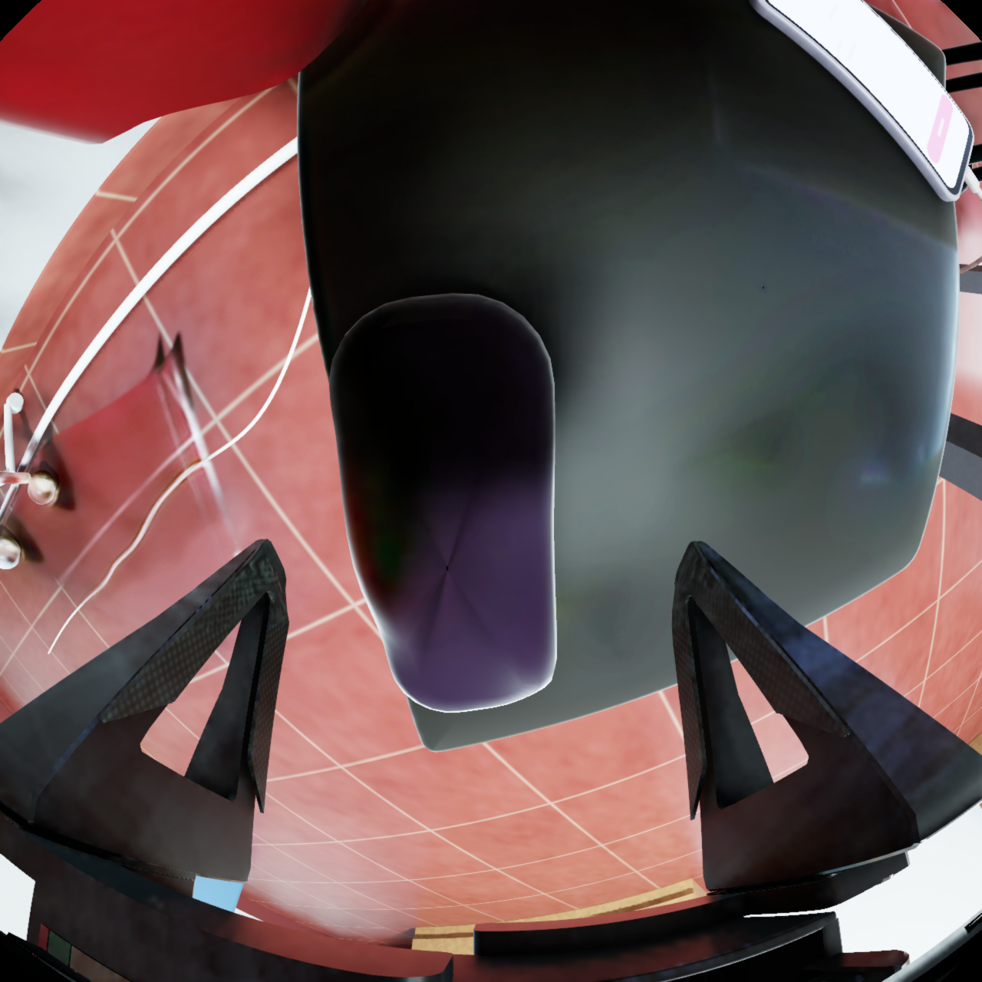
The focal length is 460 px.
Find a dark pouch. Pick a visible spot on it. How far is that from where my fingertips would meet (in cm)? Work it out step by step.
Where the fingertips would meet: at (474, 567), depth ≈ 10.0 cm
Dark pouch: at (422, 433), depth ≈ 15.1 cm
Ahead = object depth − fingertip depth = 15.1 − 10.0 = 5.1 cm
Right of the fingertips ≈ -1.9 cm
Down from the fingertips ≈ -3.6 cm
Distance = √(ahead² + right² + down²) = √(5.1² + (-1.9)² + (-3.6)²) = 6.5 cm
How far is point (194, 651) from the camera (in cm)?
6.5
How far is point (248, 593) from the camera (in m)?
0.085
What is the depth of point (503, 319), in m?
0.146
